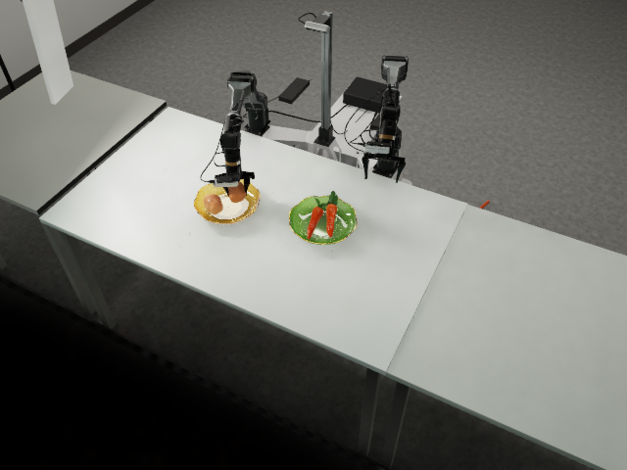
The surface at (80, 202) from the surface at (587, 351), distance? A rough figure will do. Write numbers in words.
Six feet

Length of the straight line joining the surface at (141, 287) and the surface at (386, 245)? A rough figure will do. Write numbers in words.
Five feet

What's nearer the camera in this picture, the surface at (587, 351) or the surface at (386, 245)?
The surface at (587, 351)

